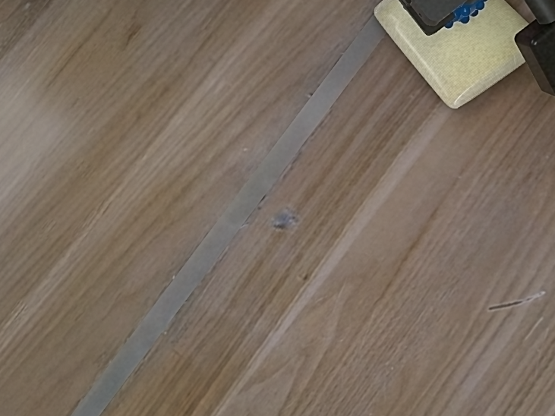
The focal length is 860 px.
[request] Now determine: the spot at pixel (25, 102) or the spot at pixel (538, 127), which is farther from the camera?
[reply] The spot at pixel (25, 102).
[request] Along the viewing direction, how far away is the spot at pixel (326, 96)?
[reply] 26 inches.
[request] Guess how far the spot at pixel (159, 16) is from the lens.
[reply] 28 inches.
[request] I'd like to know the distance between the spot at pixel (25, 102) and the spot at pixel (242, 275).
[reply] 10 inches.
